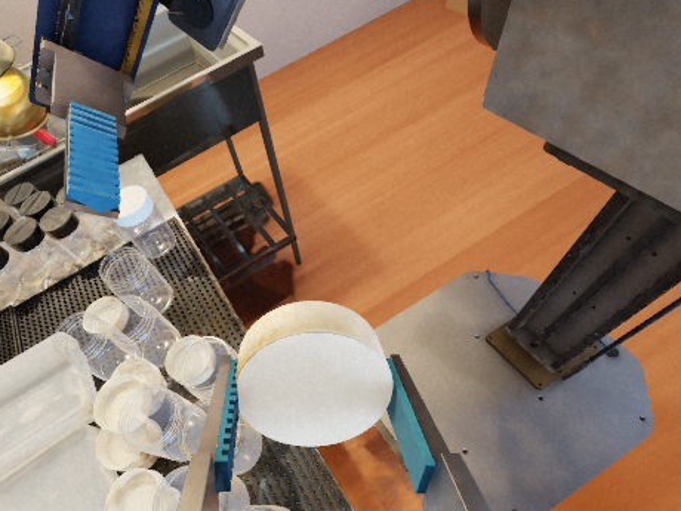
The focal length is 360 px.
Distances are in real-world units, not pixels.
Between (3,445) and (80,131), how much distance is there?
0.472 meters

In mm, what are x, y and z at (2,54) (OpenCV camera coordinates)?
(-738, -424, 696)

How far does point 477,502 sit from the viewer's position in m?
0.092

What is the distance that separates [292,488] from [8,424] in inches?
14.44

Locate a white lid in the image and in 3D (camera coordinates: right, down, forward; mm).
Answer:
(321, 360), at (-10, 40, 126)

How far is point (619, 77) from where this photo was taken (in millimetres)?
310

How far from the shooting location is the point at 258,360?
0.398 ft

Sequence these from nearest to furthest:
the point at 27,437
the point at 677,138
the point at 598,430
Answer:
the point at 677,138 → the point at 27,437 → the point at 598,430

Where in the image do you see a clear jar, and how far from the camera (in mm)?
(147, 411), 335 mm

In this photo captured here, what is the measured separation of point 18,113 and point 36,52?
2.724ft

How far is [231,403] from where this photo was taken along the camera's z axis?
0.117 meters

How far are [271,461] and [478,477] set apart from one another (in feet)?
2.142

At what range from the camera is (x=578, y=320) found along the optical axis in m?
0.844

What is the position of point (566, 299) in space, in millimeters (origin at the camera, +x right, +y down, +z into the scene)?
(440, 112, 844)

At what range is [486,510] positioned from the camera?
9.1cm

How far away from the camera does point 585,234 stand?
0.696m

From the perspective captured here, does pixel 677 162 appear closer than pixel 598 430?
Yes

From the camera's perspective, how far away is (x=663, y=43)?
28.4 cm

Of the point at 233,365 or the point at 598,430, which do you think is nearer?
the point at 233,365

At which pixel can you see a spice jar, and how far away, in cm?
(46, 255), 49.0 cm
